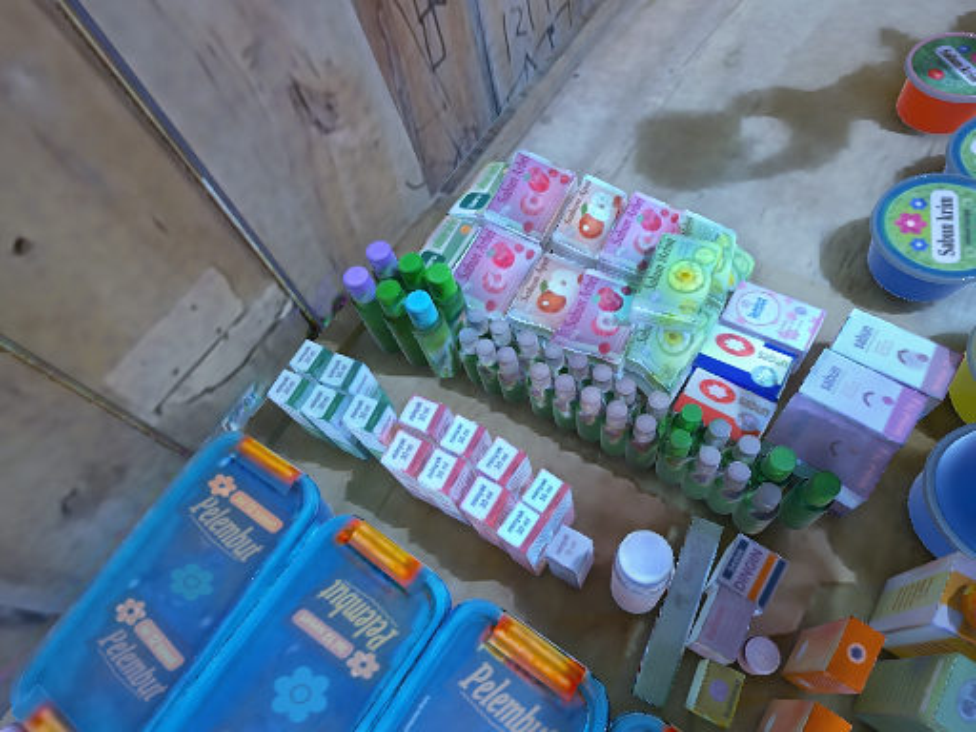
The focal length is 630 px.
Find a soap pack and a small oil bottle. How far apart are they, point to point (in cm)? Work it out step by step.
Soap pack: pixel (540, 288), depth ≈ 59.7 cm
Small oil bottle: pixel (618, 439), depth ≈ 52.2 cm
Offset across the image ≈ 14.7 cm
Depth offset = 59.7 − 52.2 = 7.5 cm
Distance = √(offset across the image² + depth offset²) = √(14.7² + 7.5²) = 16.5 cm
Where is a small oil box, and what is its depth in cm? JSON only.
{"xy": [294, 395], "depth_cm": 52.5}
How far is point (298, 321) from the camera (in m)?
0.654
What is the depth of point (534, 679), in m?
0.429
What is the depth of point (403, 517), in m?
0.564
